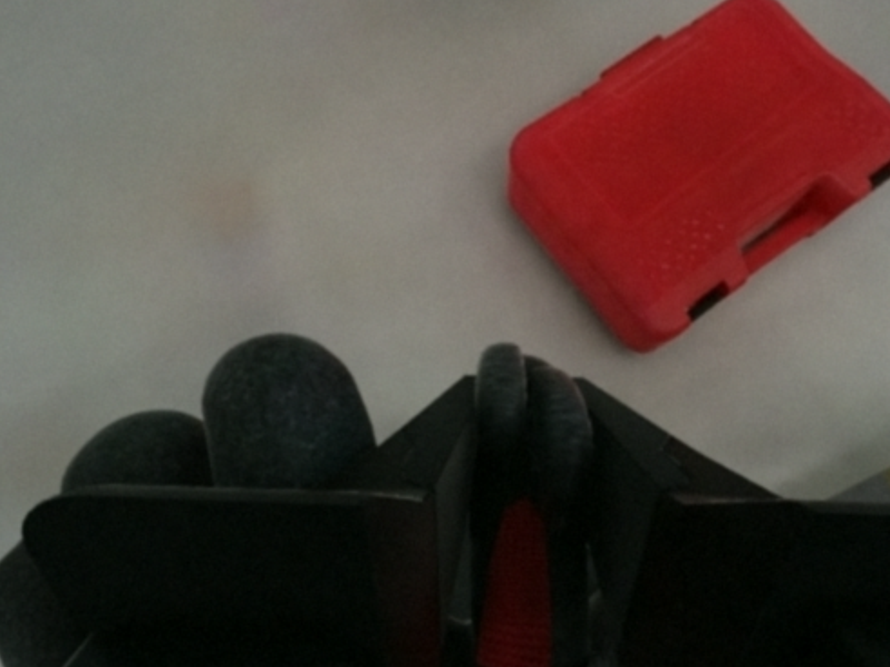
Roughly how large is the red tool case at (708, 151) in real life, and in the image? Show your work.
Real size ≈ 28.3 cm
Edge pixels: (558, 263), (835, 58)
Apparent size = √((835 − 558)² + (263 − 58)²) = 345 px
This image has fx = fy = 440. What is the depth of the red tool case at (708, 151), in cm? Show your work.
Distance from the camera = focal length × real size / apparent size = 440 × 28.3 / 345 = 36.1 cm
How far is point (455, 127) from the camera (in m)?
0.422
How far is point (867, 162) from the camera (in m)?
0.336
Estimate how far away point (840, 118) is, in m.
0.342
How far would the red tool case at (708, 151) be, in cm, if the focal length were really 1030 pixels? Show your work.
Distance from the camera = focal length × real size / apparent size = 1030 × 28.3 / 345 = 84.5 cm
